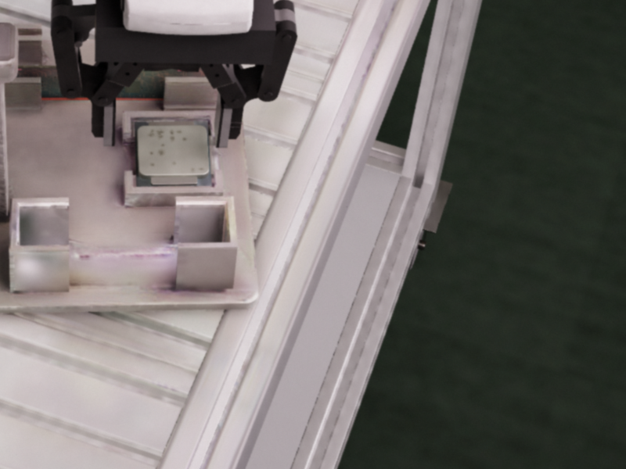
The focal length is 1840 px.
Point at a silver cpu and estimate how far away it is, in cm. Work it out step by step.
Pixel: (184, 146)
Edges: (135, 154), (209, 153)
Apparent size = √((209 − 135)² + (154 − 153)²) = 74 px
Real size ≈ 4.5 cm
Distance from the camera = focal length × real size ÷ apparent size = 1840 × 4.5 ÷ 74 = 111.9 cm
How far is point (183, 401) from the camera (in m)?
1.034
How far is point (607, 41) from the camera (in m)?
2.399
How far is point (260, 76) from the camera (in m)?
1.058
